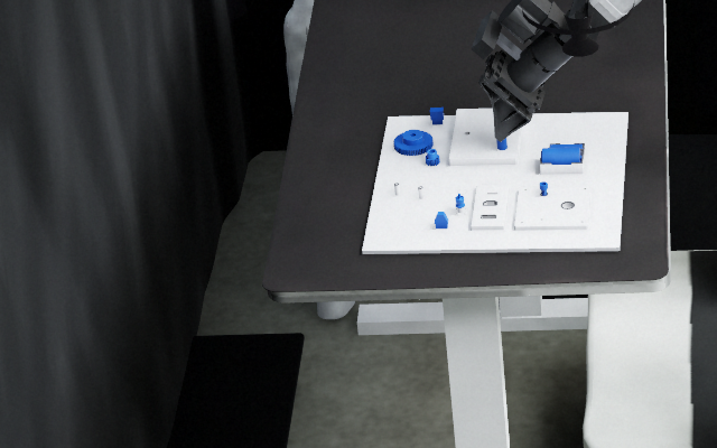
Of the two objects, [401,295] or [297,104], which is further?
[297,104]

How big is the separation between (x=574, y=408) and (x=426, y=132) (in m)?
1.01

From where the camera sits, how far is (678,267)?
522.3 centimetres

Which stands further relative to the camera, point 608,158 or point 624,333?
point 624,333

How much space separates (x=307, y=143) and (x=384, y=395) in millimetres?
997

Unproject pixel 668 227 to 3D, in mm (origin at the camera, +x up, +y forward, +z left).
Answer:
(-6, 4308, -462)

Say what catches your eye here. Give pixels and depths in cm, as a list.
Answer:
- large blue cylinder [566, 159]: 443.2 cm
- large blue disc gear [407, 139]: 453.0 cm

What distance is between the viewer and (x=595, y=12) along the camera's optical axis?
168.89 inches

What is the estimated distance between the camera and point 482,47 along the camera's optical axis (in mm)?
4352

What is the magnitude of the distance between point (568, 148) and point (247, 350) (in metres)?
1.33

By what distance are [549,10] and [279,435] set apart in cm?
132.8

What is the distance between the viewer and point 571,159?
4.43m

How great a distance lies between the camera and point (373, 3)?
4962mm

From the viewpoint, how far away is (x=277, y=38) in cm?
608.9

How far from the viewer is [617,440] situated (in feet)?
15.83

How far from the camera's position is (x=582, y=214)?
170.45 inches

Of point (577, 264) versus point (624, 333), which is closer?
point (577, 264)

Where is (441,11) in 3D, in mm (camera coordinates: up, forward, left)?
(361, 4917, -142)
